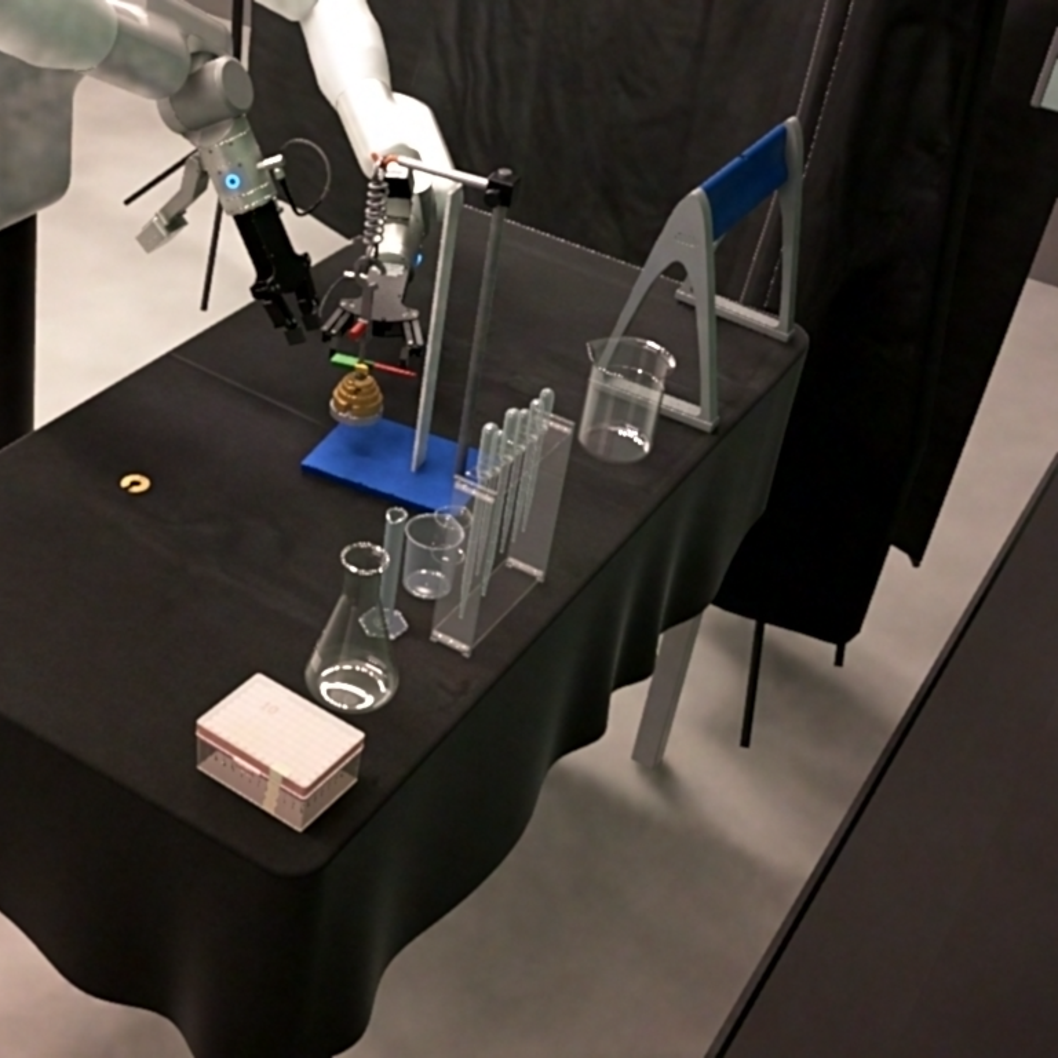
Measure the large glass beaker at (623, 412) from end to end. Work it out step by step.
Actual span ~ 14.1 cm
Opposite edges: (617, 464), (633, 337)
Apparent span = sqrt((633 - 617)**2 + (464 - 337)**2) = 128 px
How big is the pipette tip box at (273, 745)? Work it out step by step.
Actual span ~ 12.9 cm
Opposite edges: (212, 708), (345, 790)
Apparent span = sqrt((345 - 212)**2 + (790 - 708)**2) = 156 px
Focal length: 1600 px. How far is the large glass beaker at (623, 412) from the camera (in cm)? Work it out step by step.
Depth = focal length * actual span / apparent span = 1600 * 14.1 / 128 = 176.2 cm
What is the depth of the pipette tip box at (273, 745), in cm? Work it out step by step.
Depth = focal length * actual span / apparent span = 1600 * 12.9 / 156 = 132.3 cm
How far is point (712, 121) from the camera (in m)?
2.62
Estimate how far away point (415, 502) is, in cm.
165.6
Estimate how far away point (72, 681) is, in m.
1.41
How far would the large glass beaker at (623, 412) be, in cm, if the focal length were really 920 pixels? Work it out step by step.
Depth = focal length * actual span / apparent span = 920 * 14.1 / 128 = 101.3 cm
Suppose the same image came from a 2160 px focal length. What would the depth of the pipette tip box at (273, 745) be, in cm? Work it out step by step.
Depth = focal length * actual span / apparent span = 2160 * 12.9 / 156 = 178.6 cm
